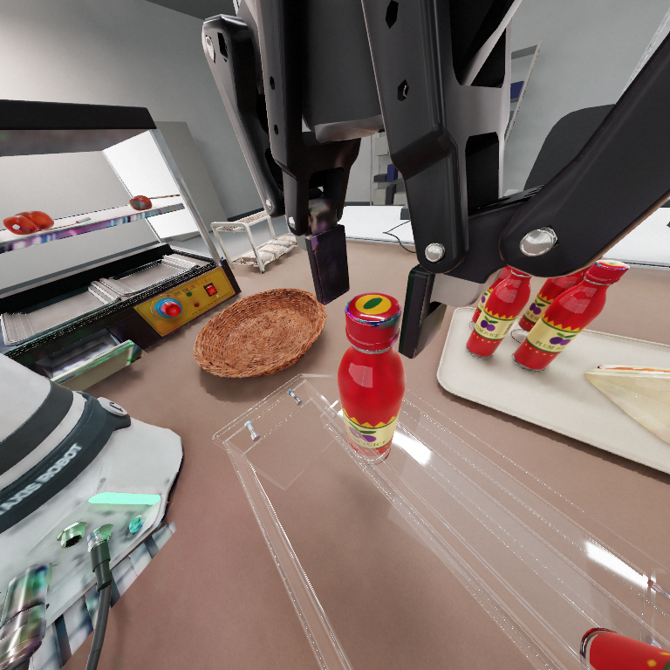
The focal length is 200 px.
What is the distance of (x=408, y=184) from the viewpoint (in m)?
0.046

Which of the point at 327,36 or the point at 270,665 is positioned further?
the point at 270,665

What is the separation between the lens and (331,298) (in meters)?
0.117

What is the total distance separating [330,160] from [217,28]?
0.050m

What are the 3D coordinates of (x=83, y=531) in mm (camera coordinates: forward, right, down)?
(195, -249, 195)

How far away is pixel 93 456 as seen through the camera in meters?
0.200

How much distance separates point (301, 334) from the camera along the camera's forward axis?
1.512ft

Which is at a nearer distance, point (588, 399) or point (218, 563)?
point (218, 563)

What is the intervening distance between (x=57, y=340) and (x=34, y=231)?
0.677ft

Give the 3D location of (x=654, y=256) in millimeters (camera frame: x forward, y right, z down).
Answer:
(605, 983, -240)

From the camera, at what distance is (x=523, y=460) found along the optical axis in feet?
0.855

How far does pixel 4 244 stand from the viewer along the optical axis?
32.3 cm

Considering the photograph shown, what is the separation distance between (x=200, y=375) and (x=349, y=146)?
1.607 feet

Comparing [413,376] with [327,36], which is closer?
[327,36]

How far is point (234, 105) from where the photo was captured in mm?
76

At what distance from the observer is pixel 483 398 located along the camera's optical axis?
1.060ft

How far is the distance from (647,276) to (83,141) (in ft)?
4.551
